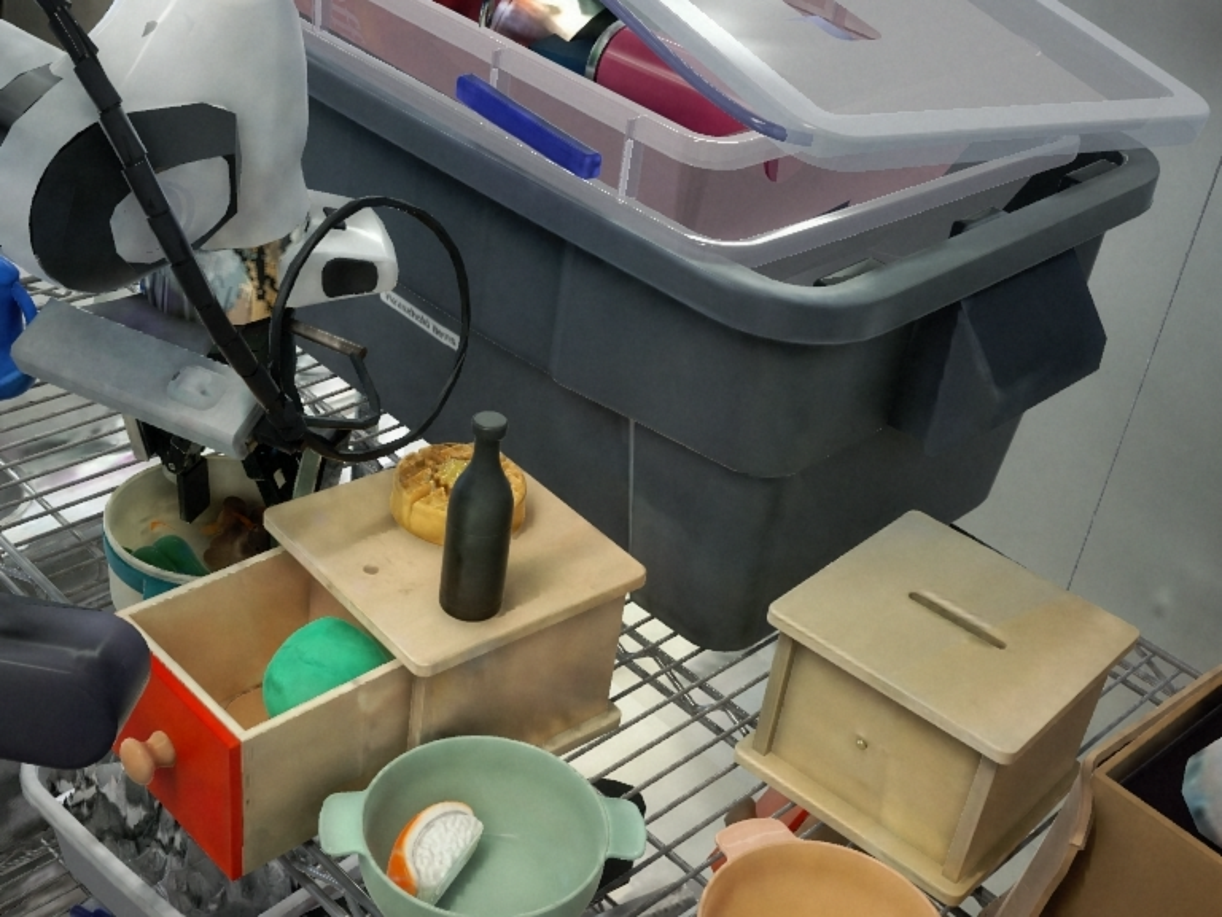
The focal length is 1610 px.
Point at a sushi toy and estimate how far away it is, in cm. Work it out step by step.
Location: (420, 866)
Endpoints: (406, 826), (461, 867)
Size in pixels = √((461 − 406)² + (867 − 826)²) = 69 px
True size ≈ 3.5 cm
Depth = focal length × true size ÷ size in pixels = 1610 × 3.5 ÷ 69 = 81.7 cm
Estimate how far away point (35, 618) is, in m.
0.408
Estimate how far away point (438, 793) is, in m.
0.818
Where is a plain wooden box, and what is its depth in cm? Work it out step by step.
Location: (888, 726)
Endpoints: (845, 837), (997, 553)
Size in pixels = √((997 − 845)² + (837 − 553)²) = 322 px
True size ≈ 18.2 cm
Depth = focal length × true size ÷ size in pixels = 1610 × 18.2 ÷ 322 = 91.0 cm
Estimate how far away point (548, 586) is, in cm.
83.5
